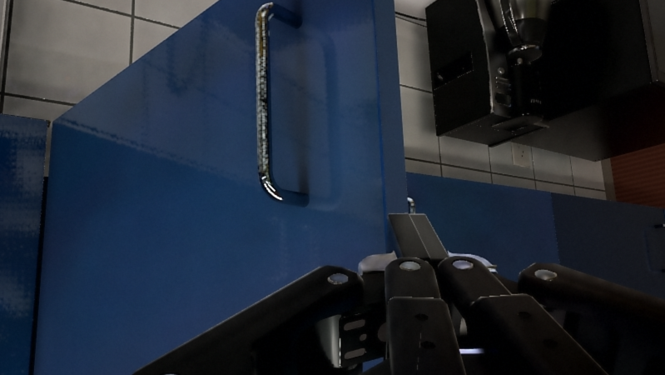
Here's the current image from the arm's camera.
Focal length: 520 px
Query: Please identify which of the black coffee machine near (480, 108) and the point at (220, 34) is nearest the camera. Format: JSON
Result: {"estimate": "point at (220, 34)"}
Query: Please identify which of the point at (611, 59) and the point at (530, 197) is nearest the camera. Format: JSON
Result: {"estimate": "point at (530, 197)"}
Query: Please identify which of the point at (24, 185) and the point at (436, 48) is nearest the camera. Format: JSON
Result: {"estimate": "point at (24, 185)"}
Query: Please identify which of the point at (257, 1) and the point at (301, 317) is nearest the camera. Format: JSON
Result: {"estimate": "point at (301, 317)"}
Query: How far is it from the black coffee machine near (480, 108) over to the point at (220, 34), in millimetres? Format: JSON
Result: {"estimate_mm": 949}
Query: How distant is the point at (436, 48) from the point at (530, 197), in millimetres? Format: JSON
Result: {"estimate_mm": 531}
